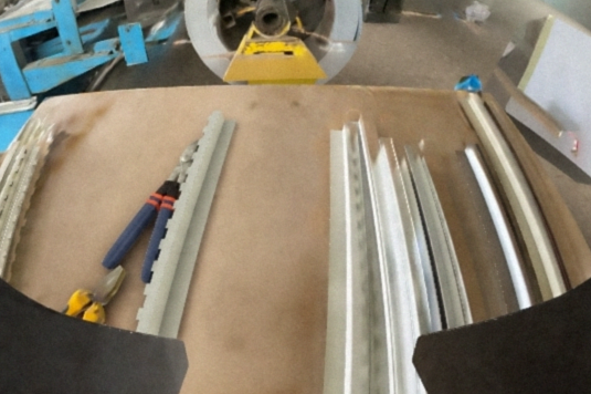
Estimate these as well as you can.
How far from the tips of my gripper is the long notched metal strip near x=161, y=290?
291 mm.

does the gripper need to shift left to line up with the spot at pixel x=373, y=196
No.

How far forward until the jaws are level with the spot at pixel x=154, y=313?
197 mm.

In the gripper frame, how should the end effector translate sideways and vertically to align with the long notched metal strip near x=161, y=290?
Left: 143 mm, then down: 121 mm.

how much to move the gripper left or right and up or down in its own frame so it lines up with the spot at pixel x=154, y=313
Left: 146 mm, then down: 137 mm.

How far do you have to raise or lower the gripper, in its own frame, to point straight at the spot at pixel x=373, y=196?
Down: 42 mm.

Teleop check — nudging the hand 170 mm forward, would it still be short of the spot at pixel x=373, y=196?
Yes.

